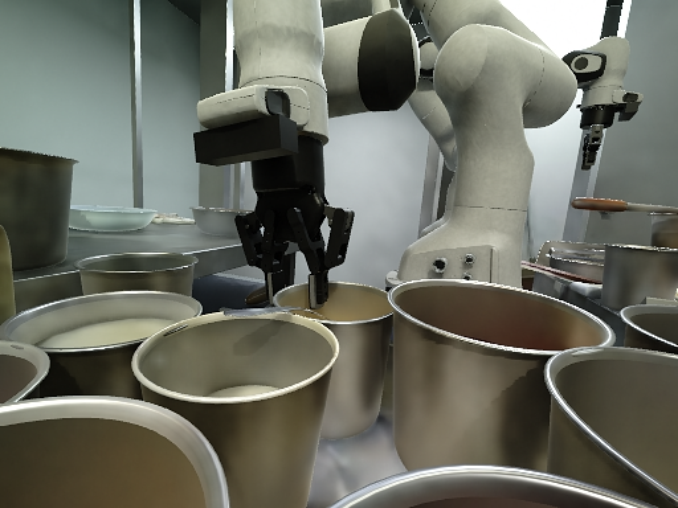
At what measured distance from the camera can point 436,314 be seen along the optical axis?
1.095 ft

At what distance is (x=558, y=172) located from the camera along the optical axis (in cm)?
168.1

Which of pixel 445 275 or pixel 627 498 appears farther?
pixel 445 275

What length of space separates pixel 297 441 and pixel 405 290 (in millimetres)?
175

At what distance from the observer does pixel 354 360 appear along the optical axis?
0.874ft

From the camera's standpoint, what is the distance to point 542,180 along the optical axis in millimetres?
1707

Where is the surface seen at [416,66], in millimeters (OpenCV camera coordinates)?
(85, -205, 343)

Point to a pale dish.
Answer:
(133,216)

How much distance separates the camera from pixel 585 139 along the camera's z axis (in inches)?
35.26

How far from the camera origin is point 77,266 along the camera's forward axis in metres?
0.322

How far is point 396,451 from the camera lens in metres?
0.279

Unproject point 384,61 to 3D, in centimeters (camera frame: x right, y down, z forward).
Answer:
(4.7, -19.8, 32.2)

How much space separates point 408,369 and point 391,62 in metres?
0.299

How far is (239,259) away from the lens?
670 mm

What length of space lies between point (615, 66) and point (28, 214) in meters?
1.260

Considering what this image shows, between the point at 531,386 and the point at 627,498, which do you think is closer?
the point at 627,498

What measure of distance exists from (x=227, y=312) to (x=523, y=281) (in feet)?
6.146

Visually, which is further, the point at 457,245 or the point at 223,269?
the point at 223,269
